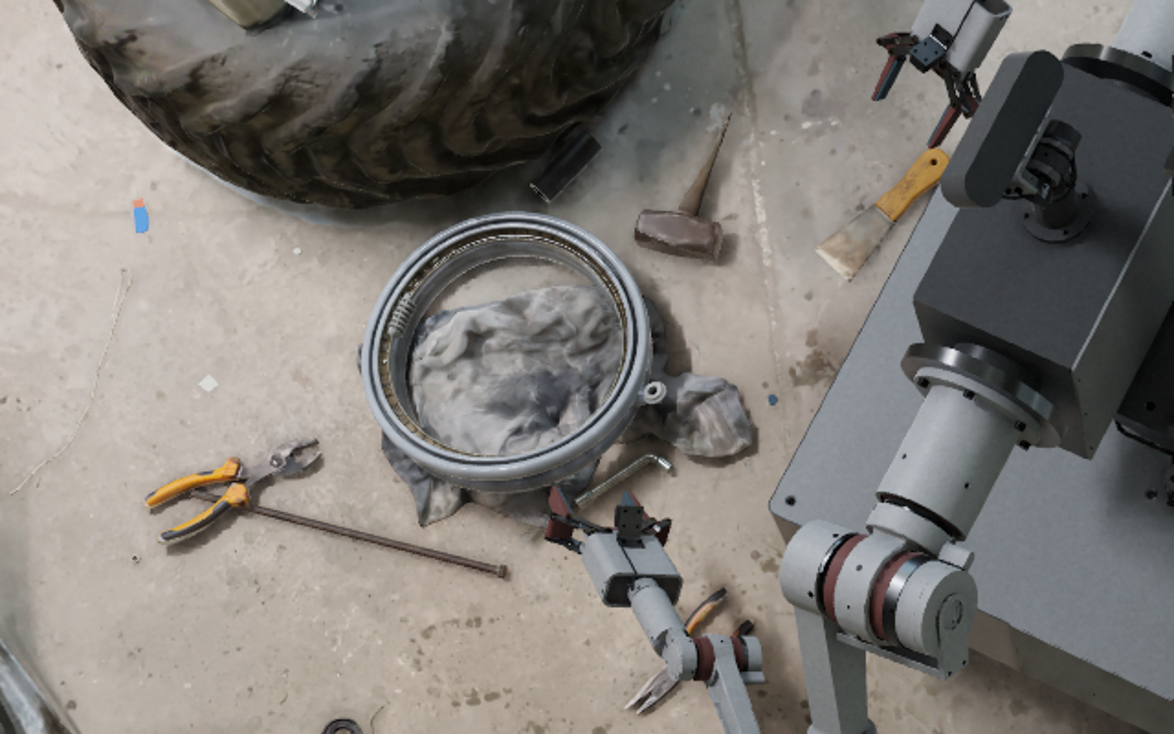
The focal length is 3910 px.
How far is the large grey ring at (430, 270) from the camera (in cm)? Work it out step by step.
Actual size ≈ 33.4 cm
Opposite edges: (401, 450), (616, 254)
Size in the image = √((616 − 401)² + (450 − 254)²) = 291 px
Distance from the camera = focal length × actual size / size in the image = 3910 × 33.4 / 291 = 448.8 cm
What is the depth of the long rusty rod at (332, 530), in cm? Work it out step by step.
Actual size ≈ 33.8 cm
Opposite edges: (233, 506), (506, 572)
Size in the image = √((506 − 233)² + (572 − 506)²) = 281 px
Distance from the camera = focal length × actual size / size in the image = 3910 × 33.8 / 281 = 470.3 cm
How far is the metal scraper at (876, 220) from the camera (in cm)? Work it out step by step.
Actual size ≈ 18.4 cm
Opposite edges: (832, 265), (944, 153)
Size in the image = √((944 − 832)² + (265 − 153)²) = 158 px
Distance from the camera = focal length × actual size / size in the image = 3910 × 18.4 / 158 = 455.3 cm
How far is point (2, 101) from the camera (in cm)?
477.8
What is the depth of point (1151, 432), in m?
3.803
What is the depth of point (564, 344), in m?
4.520
